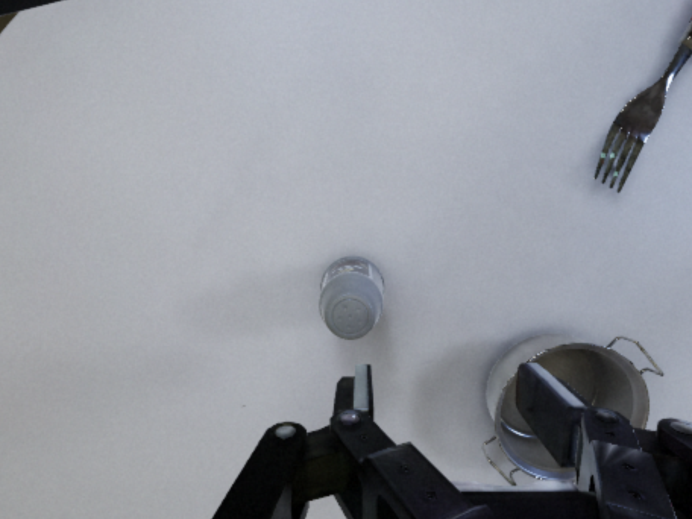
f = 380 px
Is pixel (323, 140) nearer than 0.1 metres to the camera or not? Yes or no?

no

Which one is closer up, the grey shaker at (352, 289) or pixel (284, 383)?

the grey shaker at (352, 289)

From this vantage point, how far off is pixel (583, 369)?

0.272 metres

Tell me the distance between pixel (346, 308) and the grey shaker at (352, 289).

0.011 metres

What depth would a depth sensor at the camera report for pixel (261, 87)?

0.254 metres

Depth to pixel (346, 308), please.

0.200 metres

